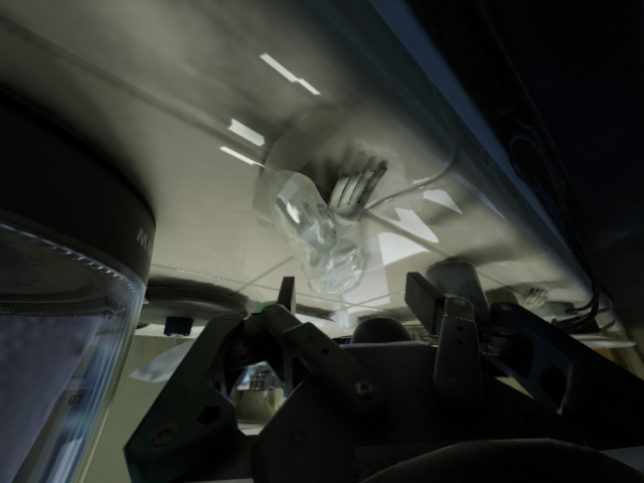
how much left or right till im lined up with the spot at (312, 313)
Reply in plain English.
2.3 centimeters to the left, approximately.
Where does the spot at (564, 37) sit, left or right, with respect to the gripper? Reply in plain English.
Right for the spot at (564, 37).
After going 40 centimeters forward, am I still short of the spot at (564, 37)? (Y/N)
N
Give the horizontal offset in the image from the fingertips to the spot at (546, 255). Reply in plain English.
Best guess: 16.5 centimeters to the right.
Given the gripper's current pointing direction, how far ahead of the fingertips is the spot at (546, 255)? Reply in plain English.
About 2.7 centimeters along the axis.
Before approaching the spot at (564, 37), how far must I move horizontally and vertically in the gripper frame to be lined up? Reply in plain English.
It's 30.9 centimeters to the right and 24.1 centimeters up in the gripper's frame.
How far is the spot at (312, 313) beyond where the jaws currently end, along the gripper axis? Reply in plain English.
Close to 17.3 centimeters.
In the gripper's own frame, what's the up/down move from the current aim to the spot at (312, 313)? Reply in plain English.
It's 12.9 centimeters down.
